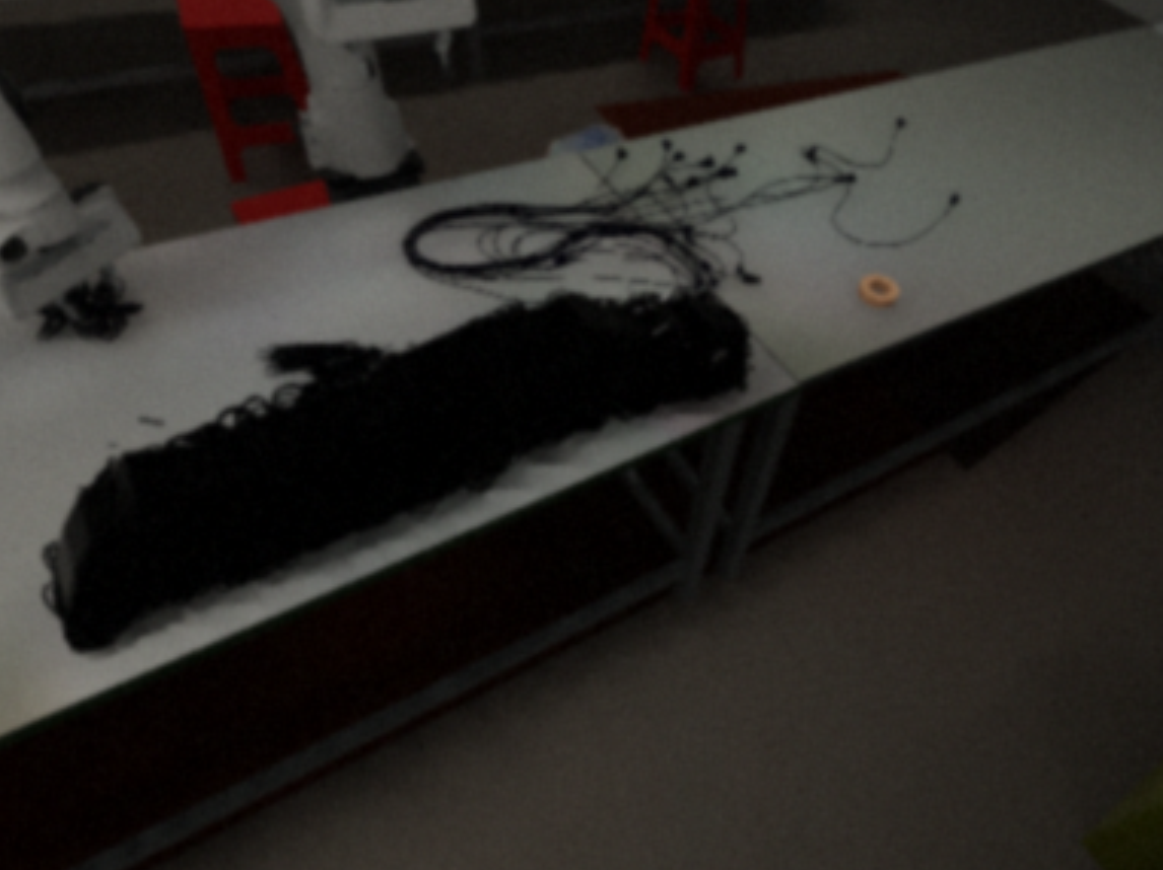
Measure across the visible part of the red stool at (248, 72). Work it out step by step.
Real size ≈ 30.2 cm
Edges: (200, 88), (298, 57)
Apparent size = √((298 - 200)² + (88 - 57)²) = 103 px
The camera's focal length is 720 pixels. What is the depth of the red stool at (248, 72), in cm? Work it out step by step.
Depth = focal length · real size / apparent size = 720 · 30.2 / 103 = 211.1 cm
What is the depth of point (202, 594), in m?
0.798
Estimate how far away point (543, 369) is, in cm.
83.1
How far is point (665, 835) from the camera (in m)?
1.416
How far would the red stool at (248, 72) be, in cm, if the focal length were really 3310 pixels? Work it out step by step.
Depth = focal length · real size / apparent size = 3310 · 30.2 / 103 = 970.5 cm
